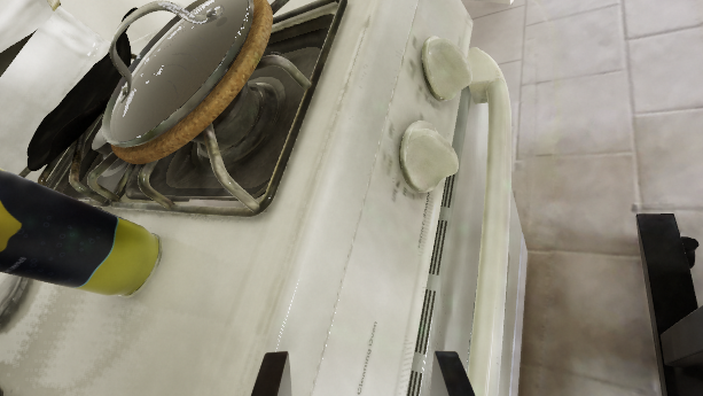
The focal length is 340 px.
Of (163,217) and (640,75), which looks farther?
(640,75)

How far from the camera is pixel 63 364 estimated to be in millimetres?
262

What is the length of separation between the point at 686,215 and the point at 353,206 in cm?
104.4

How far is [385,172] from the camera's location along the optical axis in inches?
9.34

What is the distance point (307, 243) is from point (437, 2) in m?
0.263

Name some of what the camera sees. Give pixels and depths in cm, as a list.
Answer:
- burner knob [415,154]: 24.7 cm
- grate [303,108]: 25.0 cm
- cork mat [236,70]: 23.2 cm
- pot lid [188,47]: 26.2 cm
- can [127,254]: 24.0 cm
- black pot holder [65,117]: 42.2 cm

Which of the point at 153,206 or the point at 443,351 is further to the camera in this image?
the point at 153,206

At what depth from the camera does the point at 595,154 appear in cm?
101.6

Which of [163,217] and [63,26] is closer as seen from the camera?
[163,217]

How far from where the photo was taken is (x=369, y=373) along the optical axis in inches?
8.30

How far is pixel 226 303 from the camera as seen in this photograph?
20.8 centimetres

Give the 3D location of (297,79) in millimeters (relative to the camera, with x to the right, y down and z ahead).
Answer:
(-40, -87, 251)

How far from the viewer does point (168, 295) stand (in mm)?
239

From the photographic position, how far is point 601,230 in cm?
92.0

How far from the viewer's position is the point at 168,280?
0.246 meters

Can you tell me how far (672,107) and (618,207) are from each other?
34.2cm

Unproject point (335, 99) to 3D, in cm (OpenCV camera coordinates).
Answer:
(-1.1, -7.0, 24.4)

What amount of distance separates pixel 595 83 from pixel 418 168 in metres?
1.193
